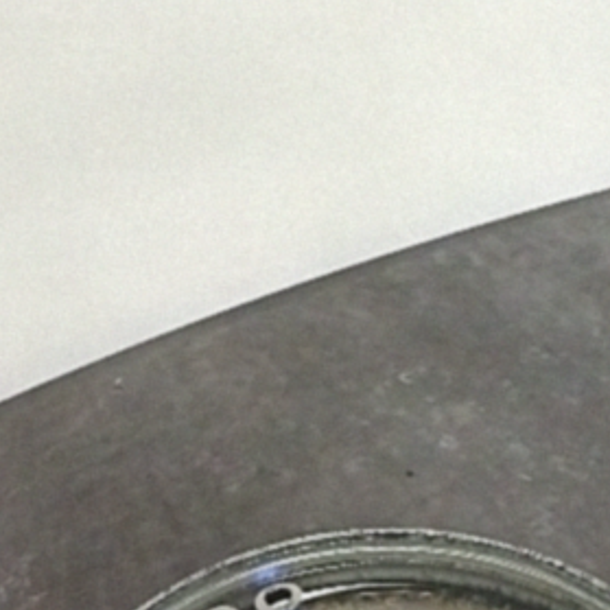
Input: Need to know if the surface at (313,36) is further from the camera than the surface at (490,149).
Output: Nope
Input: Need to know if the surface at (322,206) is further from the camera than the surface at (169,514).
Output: Yep
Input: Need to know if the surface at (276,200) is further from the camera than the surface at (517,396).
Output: Yep
